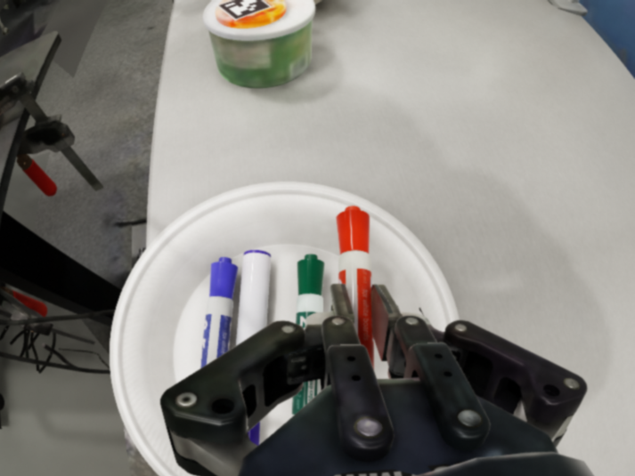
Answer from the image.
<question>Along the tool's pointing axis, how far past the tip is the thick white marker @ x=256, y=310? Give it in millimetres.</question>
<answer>37 millimeters more.</answer>
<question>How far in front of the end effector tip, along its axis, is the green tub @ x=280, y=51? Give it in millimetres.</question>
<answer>The green tub is 157 millimeters ahead.</answer>
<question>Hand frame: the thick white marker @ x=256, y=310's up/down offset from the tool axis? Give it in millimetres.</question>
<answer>Jog 25 millimeters down.</answer>
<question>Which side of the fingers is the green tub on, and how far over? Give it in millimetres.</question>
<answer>47 millimeters to the left or so.</answer>
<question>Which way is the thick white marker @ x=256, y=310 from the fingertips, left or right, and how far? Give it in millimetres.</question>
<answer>Close to 55 millimeters to the left.</answer>
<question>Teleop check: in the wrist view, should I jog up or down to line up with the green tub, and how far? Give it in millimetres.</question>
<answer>Target offset 160 millimeters up.</answer>
